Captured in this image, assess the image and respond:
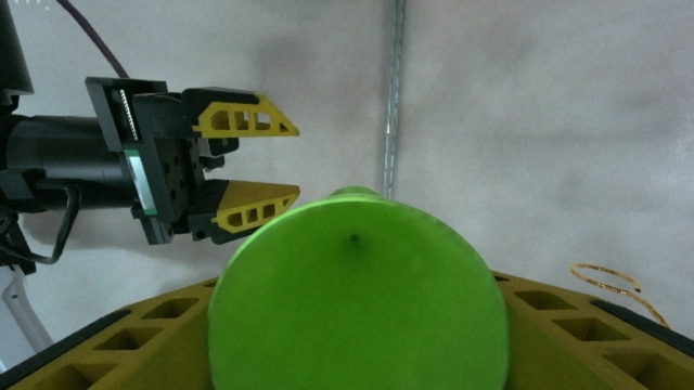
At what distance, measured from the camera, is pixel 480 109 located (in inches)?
23.75

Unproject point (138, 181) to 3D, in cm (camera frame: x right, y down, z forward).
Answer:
(-11.3, -0.7, 12.5)

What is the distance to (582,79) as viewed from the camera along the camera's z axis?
1.481 ft

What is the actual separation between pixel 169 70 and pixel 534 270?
0.91 m

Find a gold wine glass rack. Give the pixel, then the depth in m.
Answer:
(646, 306), 0.194 m

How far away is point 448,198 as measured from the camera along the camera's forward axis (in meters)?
0.71

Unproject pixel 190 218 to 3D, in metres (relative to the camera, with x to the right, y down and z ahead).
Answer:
(-0.099, 0.015, 0.146)

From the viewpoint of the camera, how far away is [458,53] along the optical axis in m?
0.63

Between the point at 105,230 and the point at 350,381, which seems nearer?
the point at 350,381

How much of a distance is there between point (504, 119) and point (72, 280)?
3.207 feet

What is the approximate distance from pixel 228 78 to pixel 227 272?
0.58 metres

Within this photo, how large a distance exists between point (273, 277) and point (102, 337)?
0.06 metres

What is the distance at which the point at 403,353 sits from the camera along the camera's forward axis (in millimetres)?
102

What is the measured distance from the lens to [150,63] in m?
0.43

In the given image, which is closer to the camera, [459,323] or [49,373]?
[49,373]

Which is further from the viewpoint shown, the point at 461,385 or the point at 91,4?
the point at 91,4

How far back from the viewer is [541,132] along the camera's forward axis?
0.51 m

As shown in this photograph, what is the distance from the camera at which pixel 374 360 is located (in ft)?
0.35
